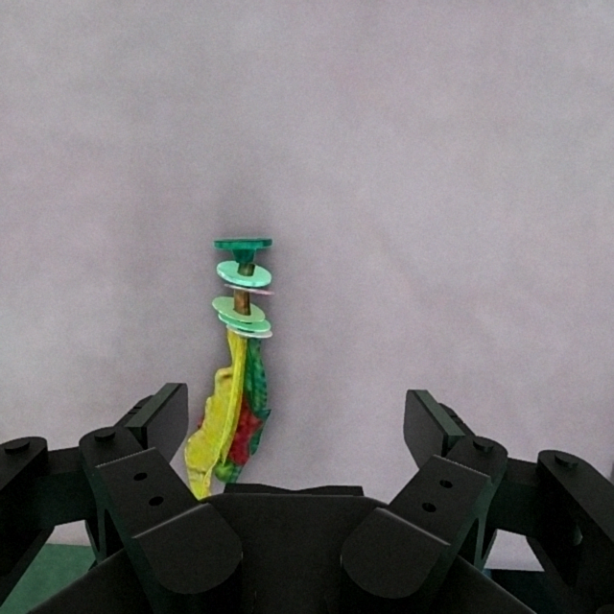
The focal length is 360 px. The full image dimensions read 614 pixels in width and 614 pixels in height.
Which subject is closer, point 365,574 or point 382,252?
point 365,574

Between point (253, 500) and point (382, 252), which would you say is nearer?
point (253, 500)

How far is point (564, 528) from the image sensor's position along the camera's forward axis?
8.9cm

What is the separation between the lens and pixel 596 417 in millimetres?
281

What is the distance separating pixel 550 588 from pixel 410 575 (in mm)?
534

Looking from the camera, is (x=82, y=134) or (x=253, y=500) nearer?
(x=253, y=500)

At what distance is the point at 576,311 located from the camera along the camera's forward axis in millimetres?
266

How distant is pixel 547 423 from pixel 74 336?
1.193ft

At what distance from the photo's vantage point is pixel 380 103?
0.240 metres

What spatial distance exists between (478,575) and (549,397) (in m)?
0.269

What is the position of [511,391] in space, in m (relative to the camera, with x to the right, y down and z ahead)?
(0.156, 0.065, 0.276)

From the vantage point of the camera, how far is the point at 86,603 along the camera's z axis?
0.053 m

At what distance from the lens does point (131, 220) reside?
0.251 m

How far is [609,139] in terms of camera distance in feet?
0.806

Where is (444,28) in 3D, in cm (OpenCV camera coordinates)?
(8.8, -17.9, 23.3)

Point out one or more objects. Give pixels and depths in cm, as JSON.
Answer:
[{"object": "curved colorful toy", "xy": [214, 438], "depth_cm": 25.2}]

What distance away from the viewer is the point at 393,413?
0.278m

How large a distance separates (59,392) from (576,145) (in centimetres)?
40.9
